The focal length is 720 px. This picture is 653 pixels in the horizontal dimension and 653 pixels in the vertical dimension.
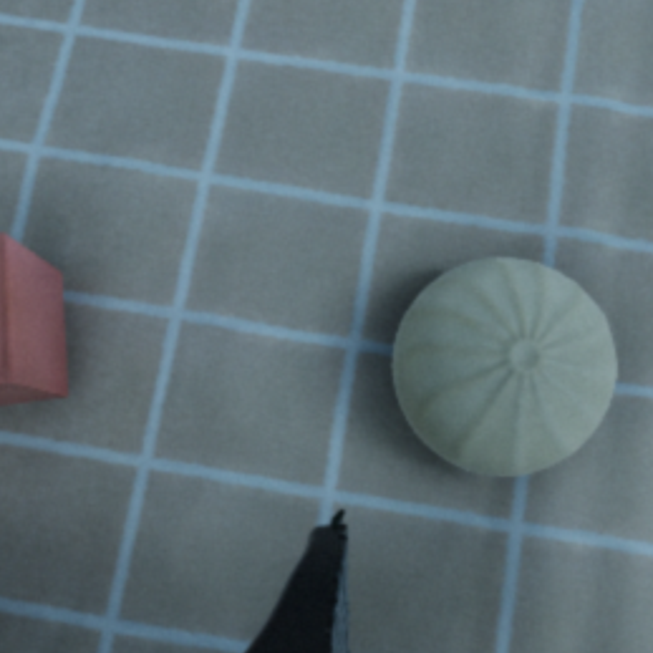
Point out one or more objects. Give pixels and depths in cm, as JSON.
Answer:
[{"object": "pink cube", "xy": [11, 344], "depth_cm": 15.9}, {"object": "white bun", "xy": [505, 339], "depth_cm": 14.9}]

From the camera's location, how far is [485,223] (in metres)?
0.195

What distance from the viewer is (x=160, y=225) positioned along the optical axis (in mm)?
198

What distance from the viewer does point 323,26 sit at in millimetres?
208

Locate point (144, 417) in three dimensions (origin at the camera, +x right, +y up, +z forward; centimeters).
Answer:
(-4.7, -2.3, 18.8)

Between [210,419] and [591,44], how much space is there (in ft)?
0.489

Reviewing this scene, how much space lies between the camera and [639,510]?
0.180m

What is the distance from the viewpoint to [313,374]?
0.620 ft

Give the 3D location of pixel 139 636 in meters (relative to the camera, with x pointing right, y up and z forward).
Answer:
(-0.045, -0.076, 0.179)

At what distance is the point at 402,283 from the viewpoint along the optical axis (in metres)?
0.193

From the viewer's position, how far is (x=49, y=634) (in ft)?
0.589

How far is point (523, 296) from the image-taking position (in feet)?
0.506
